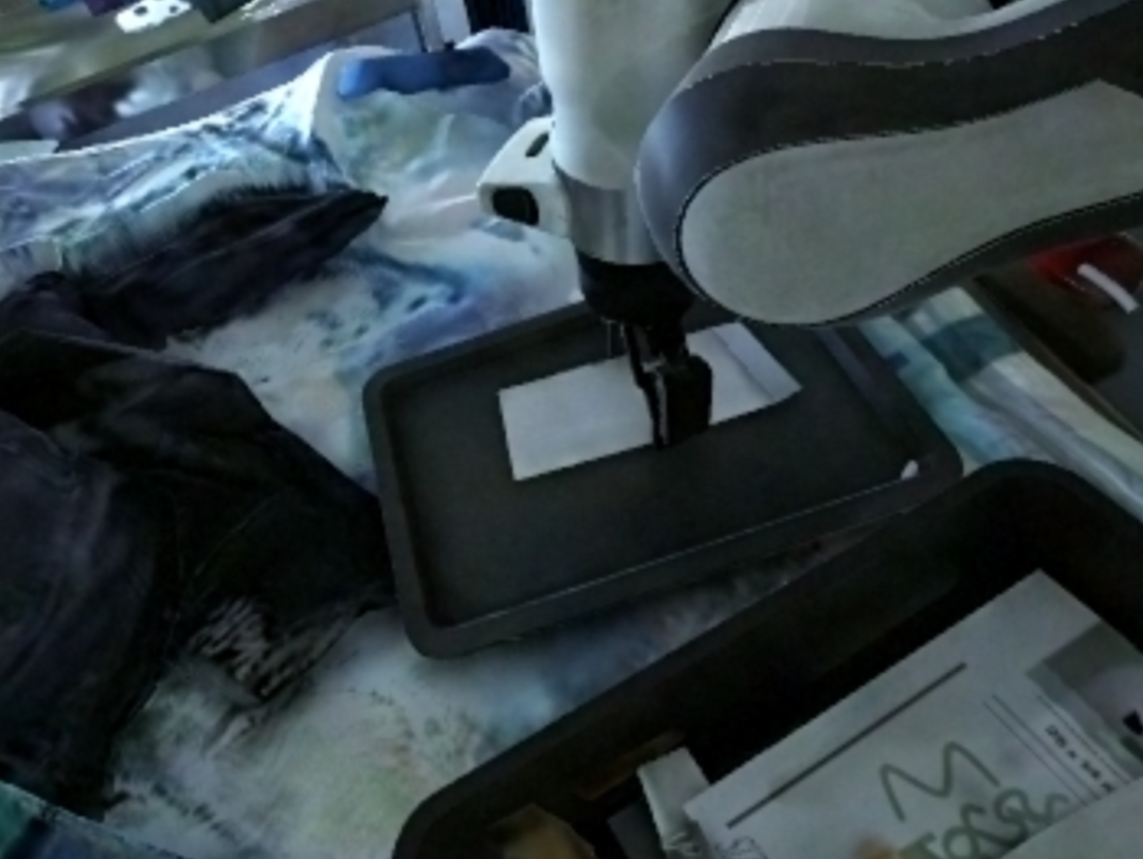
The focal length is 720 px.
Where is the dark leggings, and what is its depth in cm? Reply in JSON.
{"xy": [122, 302], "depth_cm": 67.5}
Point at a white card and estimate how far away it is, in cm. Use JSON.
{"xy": [543, 432], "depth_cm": 51.2}
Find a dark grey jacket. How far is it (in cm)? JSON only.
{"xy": [47, 641], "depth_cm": 43.6}
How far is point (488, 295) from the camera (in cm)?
64.5
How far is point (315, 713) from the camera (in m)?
0.465
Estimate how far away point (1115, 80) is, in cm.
15.7
